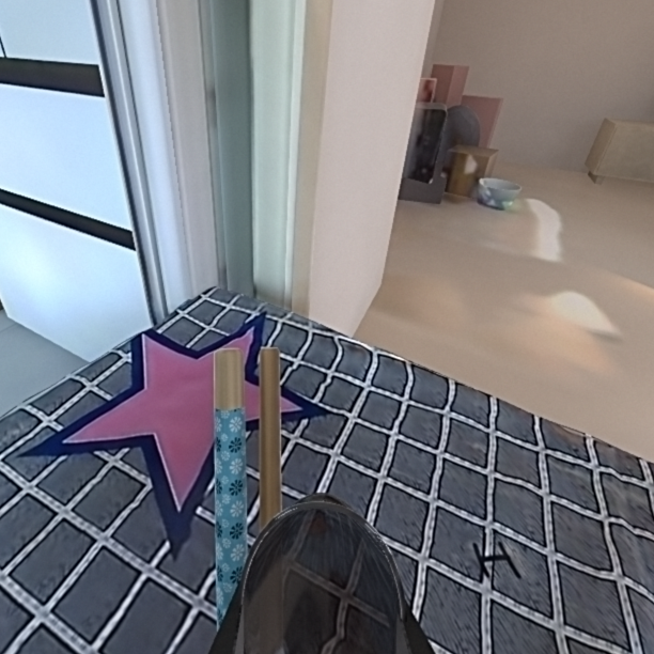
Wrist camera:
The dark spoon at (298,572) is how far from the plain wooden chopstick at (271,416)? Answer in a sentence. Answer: A string stretched from the plain wooden chopstick at (271,416) to the dark spoon at (298,572) would measure 3.8 centimeters.
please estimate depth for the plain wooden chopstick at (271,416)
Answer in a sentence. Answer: Seen from the camera, the plain wooden chopstick at (271,416) lies at a depth of 11.6 centimeters.
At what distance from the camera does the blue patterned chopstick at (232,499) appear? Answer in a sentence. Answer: The image puts the blue patterned chopstick at (232,499) at a depth of 11.2 centimeters.
